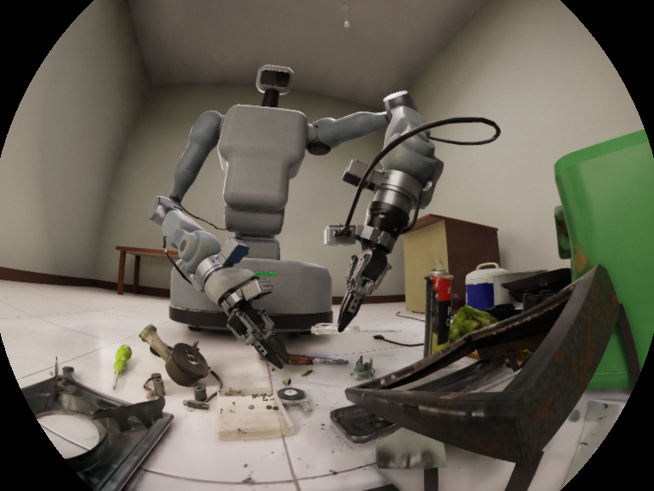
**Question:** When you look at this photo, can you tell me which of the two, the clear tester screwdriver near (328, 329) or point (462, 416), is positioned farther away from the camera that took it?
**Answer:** It's the clear tester screwdriver near (328, 329).

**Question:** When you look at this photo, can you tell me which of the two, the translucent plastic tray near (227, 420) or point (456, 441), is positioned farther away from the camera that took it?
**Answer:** It's the translucent plastic tray near (227, 420).

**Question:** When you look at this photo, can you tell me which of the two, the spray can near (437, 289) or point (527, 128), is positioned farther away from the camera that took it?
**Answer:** It's point (527, 128).

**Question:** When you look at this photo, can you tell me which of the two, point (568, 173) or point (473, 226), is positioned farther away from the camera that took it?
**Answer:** It's point (473, 226).

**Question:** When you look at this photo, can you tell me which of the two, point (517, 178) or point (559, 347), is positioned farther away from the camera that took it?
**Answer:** It's point (517, 178).

